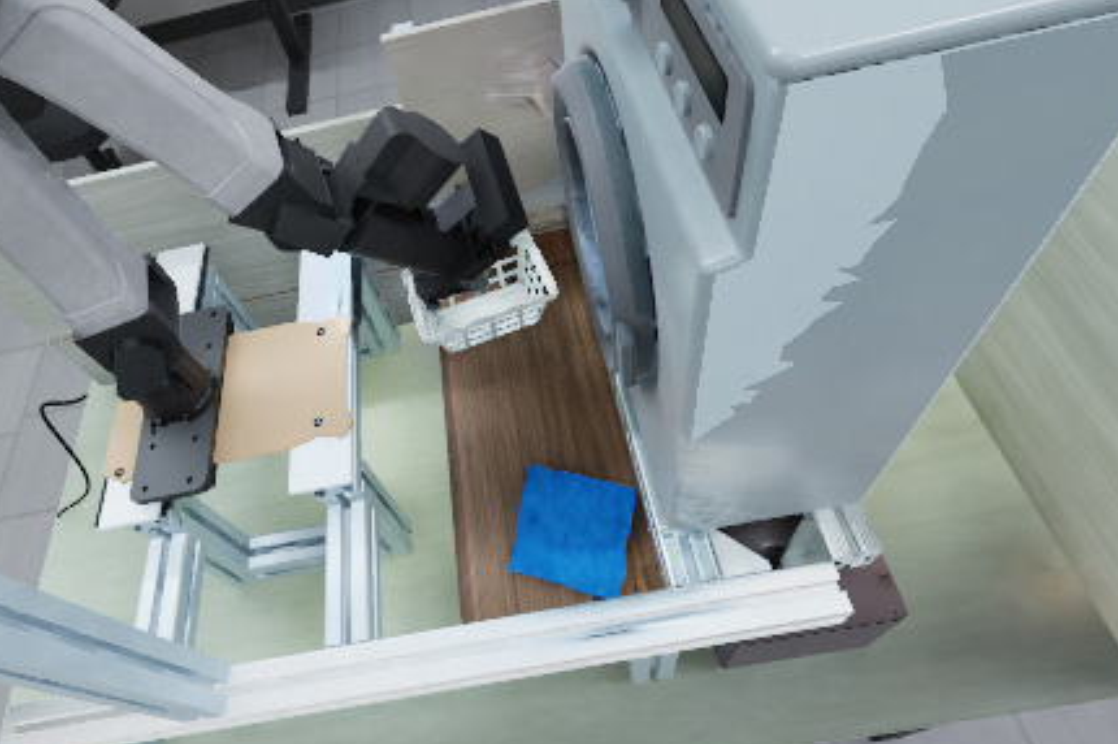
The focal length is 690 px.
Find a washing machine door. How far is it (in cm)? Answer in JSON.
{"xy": [607, 240], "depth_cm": 42.8}
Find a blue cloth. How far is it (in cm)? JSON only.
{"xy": [588, 550], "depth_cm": 60.7}
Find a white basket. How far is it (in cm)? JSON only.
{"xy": [516, 295], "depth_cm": 78.9}
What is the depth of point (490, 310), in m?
0.783
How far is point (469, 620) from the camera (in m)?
0.597
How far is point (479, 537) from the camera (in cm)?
63.7
